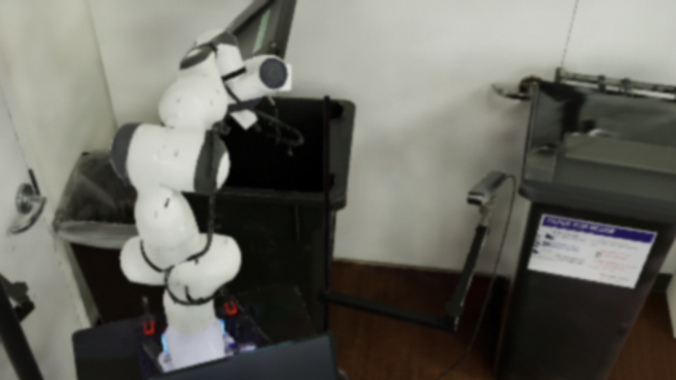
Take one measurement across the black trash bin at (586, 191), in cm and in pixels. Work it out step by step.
Physical size ≈ 40.6 cm
Opposite edges: (520, 227), (671, 247)
Apparent size = √((671 - 520)² + (247 - 227)²) = 152 px
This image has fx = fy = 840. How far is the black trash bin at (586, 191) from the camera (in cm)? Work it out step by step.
Depth = focal length × physical size / apparent size = 840 × 40.6 / 152 = 224.4 cm
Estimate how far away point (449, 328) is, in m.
1.711
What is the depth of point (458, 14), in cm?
252.5
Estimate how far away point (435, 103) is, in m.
2.769
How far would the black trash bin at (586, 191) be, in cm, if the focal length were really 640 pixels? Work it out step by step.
Depth = focal length × physical size / apparent size = 640 × 40.6 / 152 = 170.9 cm
